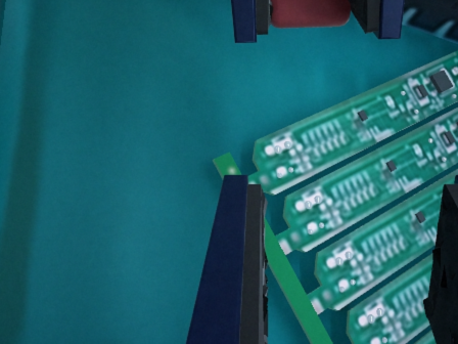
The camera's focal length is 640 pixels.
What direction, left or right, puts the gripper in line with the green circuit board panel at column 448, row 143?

right

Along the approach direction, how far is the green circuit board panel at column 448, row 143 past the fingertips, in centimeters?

about 9.5 cm

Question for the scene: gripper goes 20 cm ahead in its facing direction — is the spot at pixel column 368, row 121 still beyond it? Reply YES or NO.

NO

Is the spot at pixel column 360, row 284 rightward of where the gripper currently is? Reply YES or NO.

YES

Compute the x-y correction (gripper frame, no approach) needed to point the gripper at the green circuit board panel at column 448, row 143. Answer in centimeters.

4.4 cm to the right, then 2.5 cm down

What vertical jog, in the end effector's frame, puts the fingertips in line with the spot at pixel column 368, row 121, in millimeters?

15 mm down

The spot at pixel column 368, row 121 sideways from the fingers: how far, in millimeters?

17 mm to the right

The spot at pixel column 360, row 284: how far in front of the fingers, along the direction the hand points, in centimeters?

about 5.2 cm

